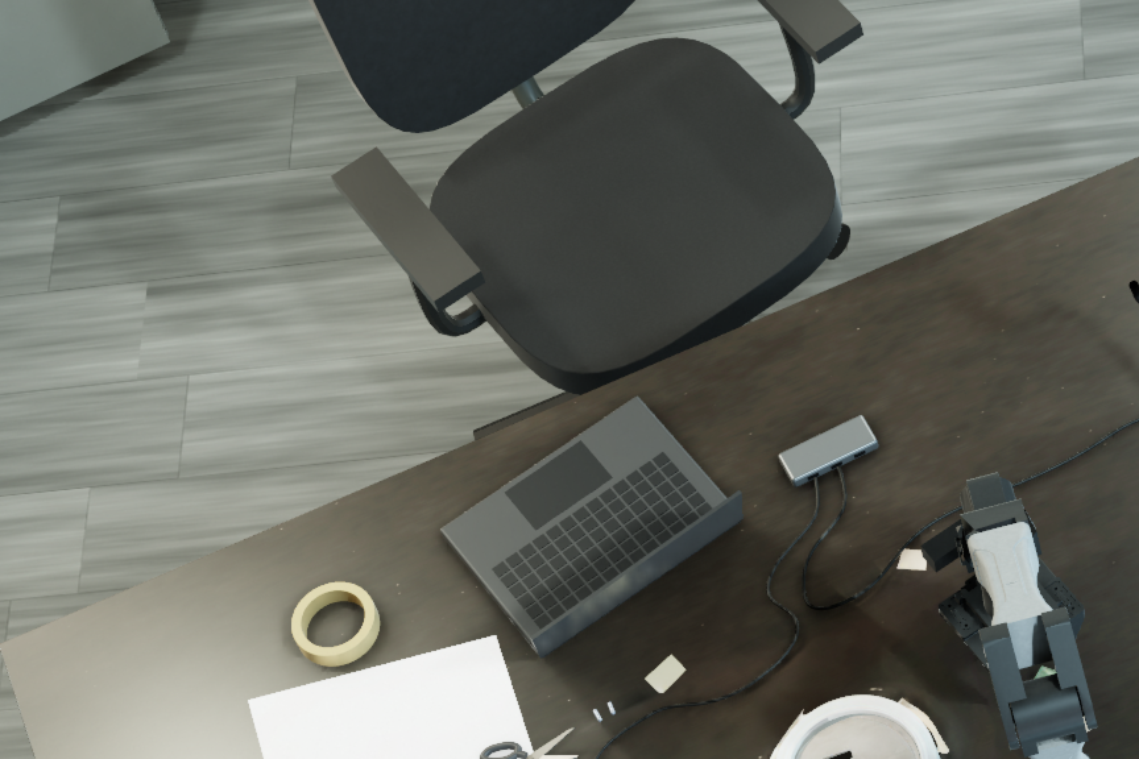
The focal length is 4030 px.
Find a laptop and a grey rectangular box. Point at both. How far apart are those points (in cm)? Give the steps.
Laptop: at (566, 542), depth ≈ 466.5 cm
Grey rectangular box: at (850, 446), depth ≈ 466.1 cm
Gap in the image plane ≈ 34.8 cm
Depth gap = 466.5 − 466.1 = 0.4 cm
Straight-line distance = √(gap in the image plane² + depth gap²) = √(34.8² + 0.4²) = 34.8 cm
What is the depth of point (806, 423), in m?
4.71
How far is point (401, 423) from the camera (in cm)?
575.7
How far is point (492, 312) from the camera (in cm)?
522.7
